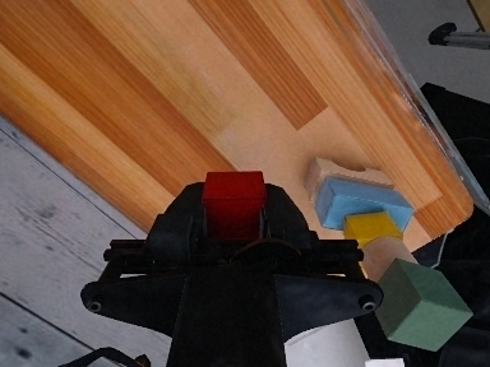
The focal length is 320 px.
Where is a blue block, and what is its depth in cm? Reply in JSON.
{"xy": [340, 207], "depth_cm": 22.3}
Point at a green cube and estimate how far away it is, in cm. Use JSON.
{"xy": [419, 319], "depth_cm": 14.8}
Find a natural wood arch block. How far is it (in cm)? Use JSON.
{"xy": [317, 173], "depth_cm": 25.0}
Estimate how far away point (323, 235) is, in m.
0.30
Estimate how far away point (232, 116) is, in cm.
25.4
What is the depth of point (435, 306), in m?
0.14
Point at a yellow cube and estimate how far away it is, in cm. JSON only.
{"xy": [360, 227], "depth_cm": 21.1}
